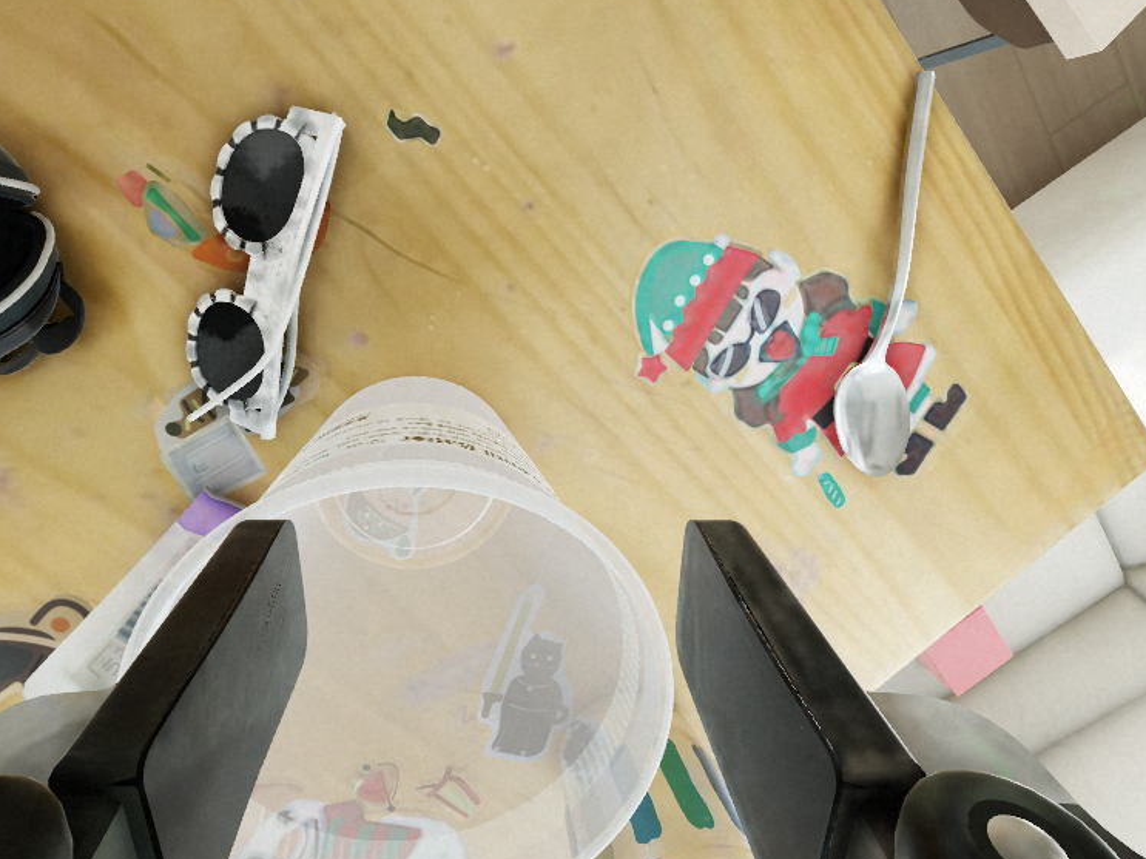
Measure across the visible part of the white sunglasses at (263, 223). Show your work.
Actual size ≈ 10.1 cm
Edge pixels: (225, 405), (285, 120)
Size in pixels = sqrt((285 - 225)^2 + (405 - 120)^2) = 291 px
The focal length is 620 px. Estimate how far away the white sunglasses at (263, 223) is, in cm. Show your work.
Distance = focal length * actual size / size in pixels = 620 * 10.1 / 291 = 21.5 cm
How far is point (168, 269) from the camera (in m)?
0.23
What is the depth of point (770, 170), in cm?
25.0
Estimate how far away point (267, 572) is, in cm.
7.1
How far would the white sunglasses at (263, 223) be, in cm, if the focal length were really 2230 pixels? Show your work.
Distance = focal length * actual size / size in pixels = 2230 * 10.1 / 291 = 77.4 cm
